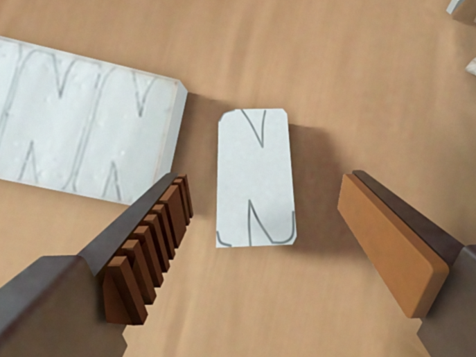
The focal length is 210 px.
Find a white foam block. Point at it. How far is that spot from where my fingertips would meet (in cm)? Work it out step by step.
Where the fingertips would meet: at (266, 193), depth: about 7.1 cm
White foam block: at (122, 136), depth: about 9.7 cm
Ahead = object depth - fingertip depth = 9.7 - 7.1 = 2.6 cm
Right of the fingertips: about -6.7 cm
Down from the fingertips: about -2.4 cm
Straight-line distance = sqrt(ahead^2 + right^2 + down^2) = sqrt(2.6^2 + (-6.7)^2 + (-2.4)^2) = 7.6 cm
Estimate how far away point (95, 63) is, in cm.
9.8
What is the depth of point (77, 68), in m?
0.098
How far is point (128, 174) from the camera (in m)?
0.096
